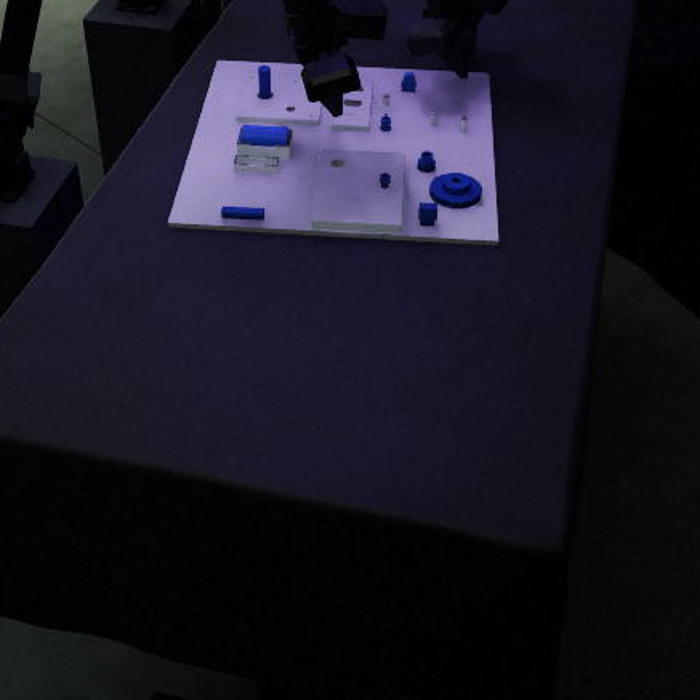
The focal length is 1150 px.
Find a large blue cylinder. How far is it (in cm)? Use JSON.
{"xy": [281, 138], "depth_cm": 142.7}
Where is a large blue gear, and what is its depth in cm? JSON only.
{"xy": [442, 191], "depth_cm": 137.3}
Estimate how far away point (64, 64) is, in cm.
312.0
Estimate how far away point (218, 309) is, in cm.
123.3
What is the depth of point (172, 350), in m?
1.185
